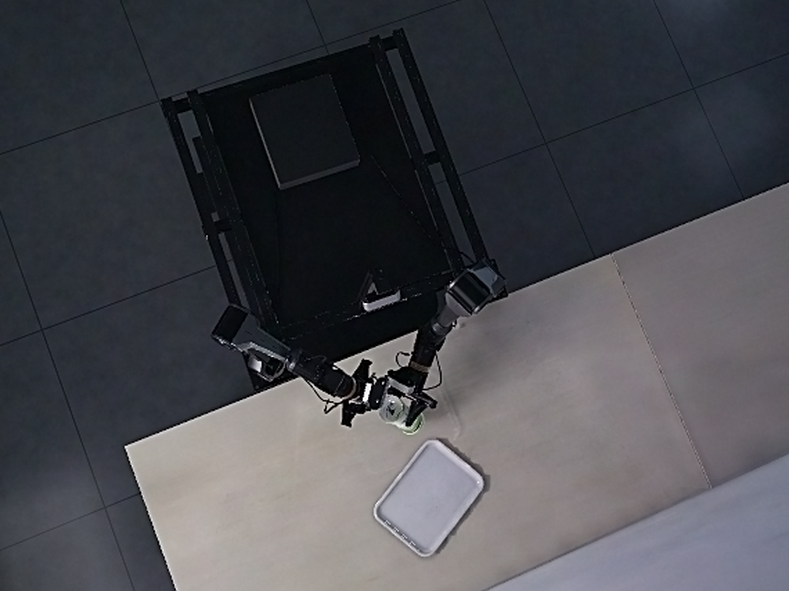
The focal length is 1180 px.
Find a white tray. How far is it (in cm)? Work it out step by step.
Position in the image: (449, 478)
Edges: (398, 536), (460, 458)
Size in pixels = √((460 - 398)² + (536 - 458)²) = 100 px
Physical size ≈ 25.9 cm
Distance from the camera = focal length × physical size / size in pixels = 1180 × 25.9 / 100 = 305.6 cm
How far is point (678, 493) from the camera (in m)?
3.23
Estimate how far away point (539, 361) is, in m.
3.25
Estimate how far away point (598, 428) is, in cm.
323.4
